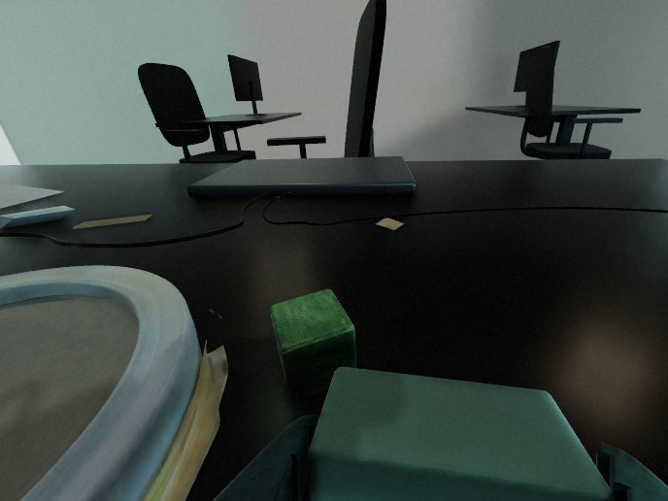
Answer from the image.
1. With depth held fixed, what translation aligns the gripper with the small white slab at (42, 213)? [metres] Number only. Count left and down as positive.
[0.33, -0.06]
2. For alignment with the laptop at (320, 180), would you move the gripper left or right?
left
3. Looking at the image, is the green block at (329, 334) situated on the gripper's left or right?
left
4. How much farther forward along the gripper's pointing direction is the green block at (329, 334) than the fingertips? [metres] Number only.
0.03
